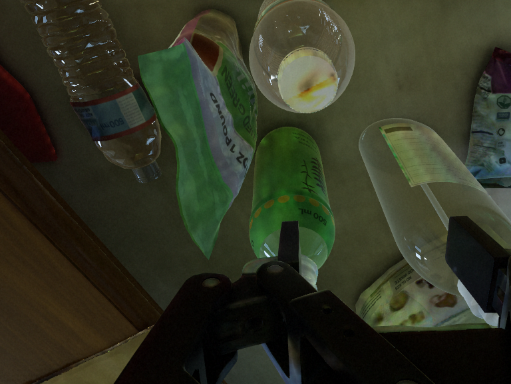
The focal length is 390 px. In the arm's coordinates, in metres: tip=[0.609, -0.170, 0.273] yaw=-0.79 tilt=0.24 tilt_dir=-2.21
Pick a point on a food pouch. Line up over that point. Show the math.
Food pouch: at (211, 125)
Spot straight below the gripper: (315, 75)
Error right in the image ≈ -0.076 m
Error up in the image ≈ 0.020 m, ignoring height (the point only appears below the landing spot because of the viewpoint)
Image right, in the arm's axes = (cos(yaw), sin(yaw)) = (cos(-0.79), sin(-0.79)) = (0.704, -0.710)
Image up, in the arm's axes = (-sin(yaw), cos(yaw)) = (0.710, 0.704)
Move = error right · image right + error up · image up = -0.076 · (0.704, -0.710) + 0.020 · (0.710, 0.704) = (-0.039, 0.068) m
Goal = tip + move = (0.609, -0.170) + (-0.039, 0.068) = (0.570, -0.102) m
Length of the move = √((-0.039)² + 0.068²) = 0.078 m
Already lined up (within 0.02 m)? 0.078 ≥ 0.02, so no
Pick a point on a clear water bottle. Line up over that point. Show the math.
Clear water bottle: at (110, 95)
Spot straight below the gripper: (315, 75)
Error right in the image ≈ -0.177 m
Error up in the image ≈ 0.003 m
Image right, in the arm's axes = (cos(yaw), sin(yaw)) = (cos(-0.79), sin(-0.79)) = (0.704, -0.710)
Image up, in the arm's axes = (-sin(yaw), cos(yaw)) = (0.710, 0.704)
Move = error right · image right + error up · image up = -0.177 · (0.704, -0.710) + 0.003 · (0.710, 0.704) = (-0.122, 0.128) m
Goal = tip + move = (0.609, -0.170) + (-0.122, 0.128) = (0.487, -0.042) m
Length of the move = √((-0.122)² + 0.128²) = 0.177 m
Already lined up (within 0.02 m)? 0.177 ≥ 0.02, so no
